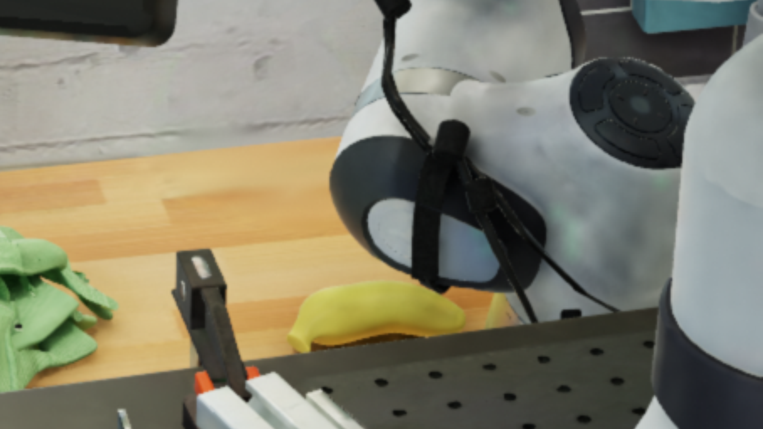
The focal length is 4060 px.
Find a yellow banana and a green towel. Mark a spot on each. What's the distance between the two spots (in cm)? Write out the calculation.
Yellow banana: at (358, 320), depth ≈ 215.0 cm
Green towel: at (21, 315), depth ≈ 213.9 cm
Difference in the image plane ≈ 17.8 cm
Depth difference = 215.0 - 213.9 = 1.1 cm
Total distance = √(difference in the image plane² + depth difference²) = √(17.8² + 1.1²) = 17.8 cm
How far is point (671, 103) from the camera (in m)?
1.94
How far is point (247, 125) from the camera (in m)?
2.34
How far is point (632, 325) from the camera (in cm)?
186.0
